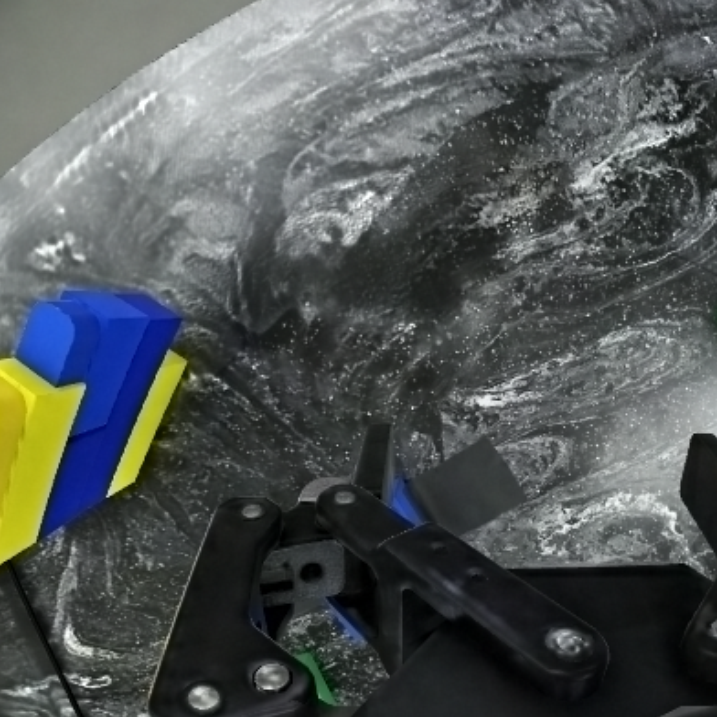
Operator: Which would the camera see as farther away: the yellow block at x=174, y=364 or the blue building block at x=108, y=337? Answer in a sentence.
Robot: The yellow block is further away.
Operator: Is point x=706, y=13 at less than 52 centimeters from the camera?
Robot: yes
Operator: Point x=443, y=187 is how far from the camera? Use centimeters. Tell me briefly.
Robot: 32.9 centimeters or so.
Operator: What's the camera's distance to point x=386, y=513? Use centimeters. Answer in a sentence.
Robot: It's 10.8 centimeters away.
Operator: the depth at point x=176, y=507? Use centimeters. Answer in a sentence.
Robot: That's 37.2 centimeters.
